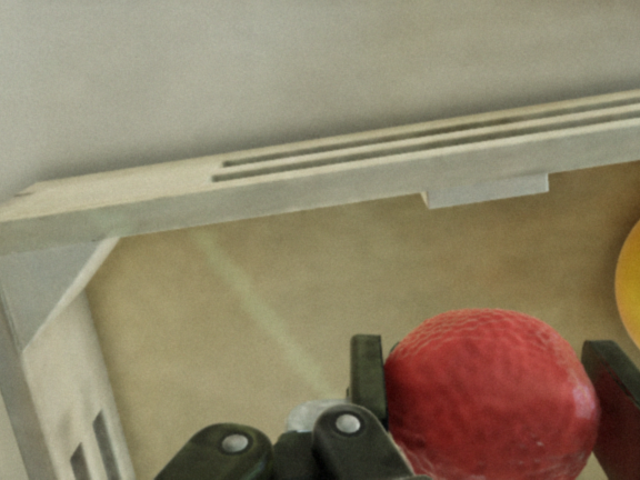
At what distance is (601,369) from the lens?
0.15m

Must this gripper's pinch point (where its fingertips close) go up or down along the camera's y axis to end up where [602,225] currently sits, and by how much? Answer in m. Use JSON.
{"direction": "up", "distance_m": 0.038}

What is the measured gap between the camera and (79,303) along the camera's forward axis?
236 millimetres

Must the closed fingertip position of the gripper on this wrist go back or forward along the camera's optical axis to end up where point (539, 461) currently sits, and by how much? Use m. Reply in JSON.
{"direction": "back", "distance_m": 0.033}

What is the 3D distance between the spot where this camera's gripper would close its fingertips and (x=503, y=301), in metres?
0.08

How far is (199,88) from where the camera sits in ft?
0.75

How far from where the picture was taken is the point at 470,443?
13.8 centimetres

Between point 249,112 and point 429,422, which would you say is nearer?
point 429,422

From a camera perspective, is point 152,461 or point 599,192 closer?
point 599,192

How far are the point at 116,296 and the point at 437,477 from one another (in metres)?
0.14

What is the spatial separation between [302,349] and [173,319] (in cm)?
4.5

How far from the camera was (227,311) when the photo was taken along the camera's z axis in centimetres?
24.4

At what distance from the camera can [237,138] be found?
0.23m

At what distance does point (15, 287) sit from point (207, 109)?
8.1 centimetres

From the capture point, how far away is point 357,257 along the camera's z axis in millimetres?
237

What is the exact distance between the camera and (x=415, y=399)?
14.5cm

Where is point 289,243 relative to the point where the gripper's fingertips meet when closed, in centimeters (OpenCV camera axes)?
(-4.7, -3.2, 6.7)

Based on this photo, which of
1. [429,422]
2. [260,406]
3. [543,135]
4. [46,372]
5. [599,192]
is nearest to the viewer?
[429,422]

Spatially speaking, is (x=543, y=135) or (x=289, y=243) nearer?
(x=543, y=135)

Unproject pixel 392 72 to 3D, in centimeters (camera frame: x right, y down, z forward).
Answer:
(2.3, -5.3, 22.5)

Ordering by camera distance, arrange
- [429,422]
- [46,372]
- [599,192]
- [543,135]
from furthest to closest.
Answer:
[599,192] → [46,372] → [543,135] → [429,422]

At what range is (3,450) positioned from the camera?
10.55 inches

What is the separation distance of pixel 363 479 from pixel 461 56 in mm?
154

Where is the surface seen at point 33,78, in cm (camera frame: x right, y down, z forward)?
(-9.1, -5.1, 22.8)

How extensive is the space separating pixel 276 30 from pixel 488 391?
0.442 feet

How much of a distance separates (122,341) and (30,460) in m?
0.05

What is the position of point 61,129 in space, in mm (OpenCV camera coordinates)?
(-84, -36, 232)
